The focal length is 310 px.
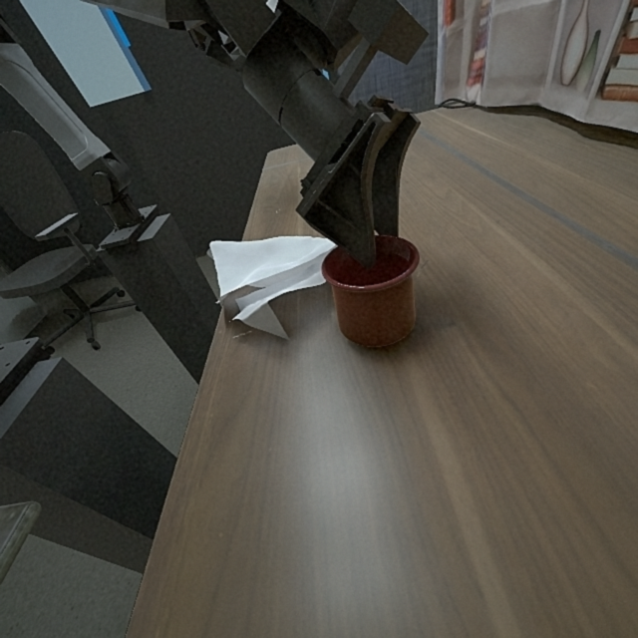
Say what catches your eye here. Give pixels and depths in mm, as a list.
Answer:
- red cup (358, 300): 282 mm
- white napkin (248, 260): 488 mm

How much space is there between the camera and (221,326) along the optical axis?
39.9 centimetres

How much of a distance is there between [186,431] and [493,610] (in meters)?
0.255

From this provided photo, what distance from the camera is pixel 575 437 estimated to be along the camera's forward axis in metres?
0.217

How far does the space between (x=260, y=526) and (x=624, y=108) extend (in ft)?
2.577

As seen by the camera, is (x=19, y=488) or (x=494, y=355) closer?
(x=494, y=355)

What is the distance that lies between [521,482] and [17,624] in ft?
5.035

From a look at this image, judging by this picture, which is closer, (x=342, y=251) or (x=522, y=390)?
(x=522, y=390)

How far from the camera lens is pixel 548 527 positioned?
0.185 metres

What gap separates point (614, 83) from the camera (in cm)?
51.4

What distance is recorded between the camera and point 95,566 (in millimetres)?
1026

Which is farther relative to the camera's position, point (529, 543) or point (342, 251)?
point (342, 251)

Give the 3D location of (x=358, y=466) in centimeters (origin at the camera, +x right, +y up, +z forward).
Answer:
(3.0, -11.1, 23.4)

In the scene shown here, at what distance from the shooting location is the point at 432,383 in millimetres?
273

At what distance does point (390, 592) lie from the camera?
7.02 inches

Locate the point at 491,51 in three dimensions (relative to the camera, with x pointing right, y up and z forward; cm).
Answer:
(43.4, 67.1, 78.1)

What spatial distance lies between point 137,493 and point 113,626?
2.547 ft

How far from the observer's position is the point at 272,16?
233mm
